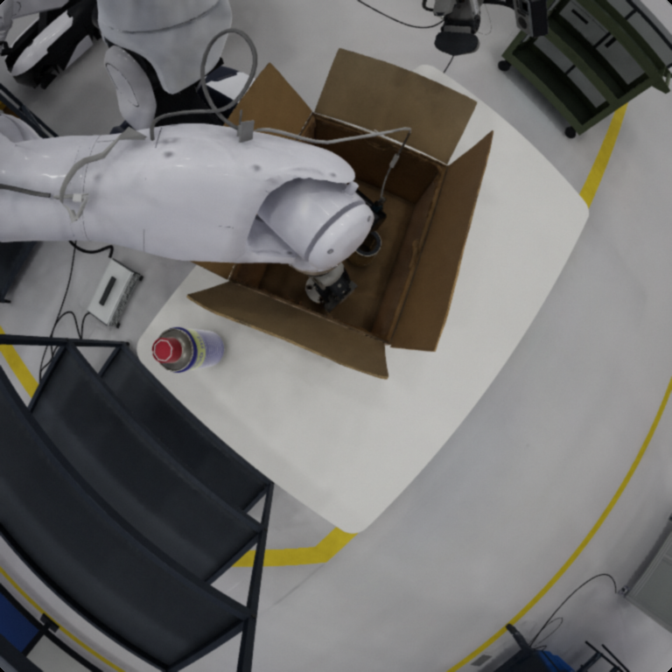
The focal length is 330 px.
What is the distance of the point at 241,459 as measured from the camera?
1.090 m

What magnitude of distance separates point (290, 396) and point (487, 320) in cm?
41.7

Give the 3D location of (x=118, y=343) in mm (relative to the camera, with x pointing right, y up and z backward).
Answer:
(-803, -27, -1018)

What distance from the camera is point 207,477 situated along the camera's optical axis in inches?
42.86

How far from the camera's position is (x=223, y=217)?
0.208 m

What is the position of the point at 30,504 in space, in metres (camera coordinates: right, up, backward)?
(-0.625, -0.344, -0.388)

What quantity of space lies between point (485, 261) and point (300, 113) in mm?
455

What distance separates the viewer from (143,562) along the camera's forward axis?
1.373 ft

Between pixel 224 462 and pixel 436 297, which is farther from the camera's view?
pixel 224 462

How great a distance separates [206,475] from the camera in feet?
3.570

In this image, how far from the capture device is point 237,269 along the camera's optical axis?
42.9 cm

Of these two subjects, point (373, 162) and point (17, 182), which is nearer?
point (17, 182)

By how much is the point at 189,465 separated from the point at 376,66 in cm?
130.0

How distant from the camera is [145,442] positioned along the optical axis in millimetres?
747

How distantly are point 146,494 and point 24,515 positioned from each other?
0.384m

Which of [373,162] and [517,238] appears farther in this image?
[517,238]

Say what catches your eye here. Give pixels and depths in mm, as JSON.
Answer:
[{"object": "white box", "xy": [110, 290], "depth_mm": 1038}, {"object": "spray can", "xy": [210, 346], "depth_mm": 490}, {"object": "trolley", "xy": [577, 122], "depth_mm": 1194}]

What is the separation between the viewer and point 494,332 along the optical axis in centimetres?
61.2
